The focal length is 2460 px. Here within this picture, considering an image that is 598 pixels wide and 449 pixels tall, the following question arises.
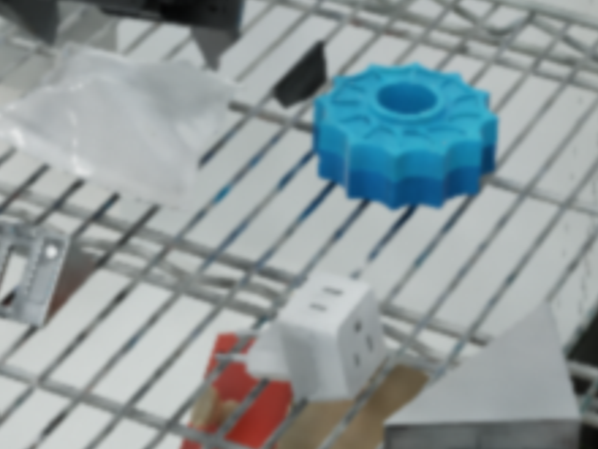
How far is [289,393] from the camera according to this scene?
122.1 centimetres

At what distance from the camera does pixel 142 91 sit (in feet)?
3.674

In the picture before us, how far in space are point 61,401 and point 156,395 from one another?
81 millimetres

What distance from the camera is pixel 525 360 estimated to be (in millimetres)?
947

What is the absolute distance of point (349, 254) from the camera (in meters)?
2.190

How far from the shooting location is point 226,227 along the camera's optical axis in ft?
7.331

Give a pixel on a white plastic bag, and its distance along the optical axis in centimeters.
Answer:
(88,102), 108.5 centimeters

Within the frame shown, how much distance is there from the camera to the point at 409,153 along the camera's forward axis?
107.8 cm

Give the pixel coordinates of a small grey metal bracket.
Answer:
[42,270]

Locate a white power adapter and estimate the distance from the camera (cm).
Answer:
(327,357), 96.9 cm

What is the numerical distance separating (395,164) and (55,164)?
148mm

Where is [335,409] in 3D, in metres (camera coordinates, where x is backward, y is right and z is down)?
(-1.228, 0.018, 0.092)

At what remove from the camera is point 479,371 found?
3.084ft

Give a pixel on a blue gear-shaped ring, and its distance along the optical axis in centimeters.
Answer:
[360, 142], 108.1 centimeters

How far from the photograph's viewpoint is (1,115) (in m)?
1.084

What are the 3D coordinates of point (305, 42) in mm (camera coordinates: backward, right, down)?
(-2093, 6, -155)
